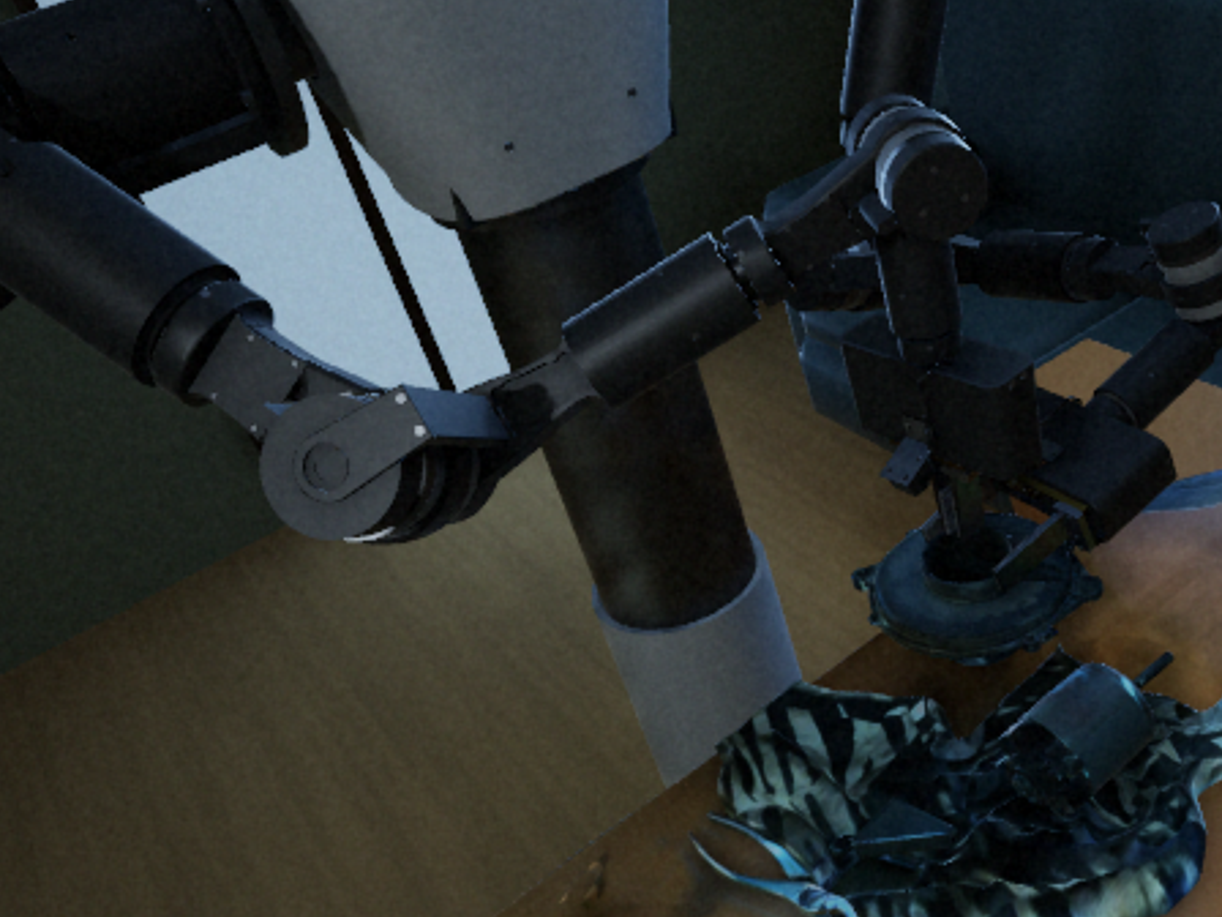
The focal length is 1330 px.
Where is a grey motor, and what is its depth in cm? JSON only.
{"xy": [1070, 730], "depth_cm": 84.4}
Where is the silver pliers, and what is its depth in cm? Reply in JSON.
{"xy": [814, 896], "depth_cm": 86.4}
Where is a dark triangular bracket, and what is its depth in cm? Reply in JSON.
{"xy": [893, 822], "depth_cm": 87.7}
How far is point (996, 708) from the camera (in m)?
0.974
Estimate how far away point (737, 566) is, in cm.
127.0
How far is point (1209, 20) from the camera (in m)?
2.253
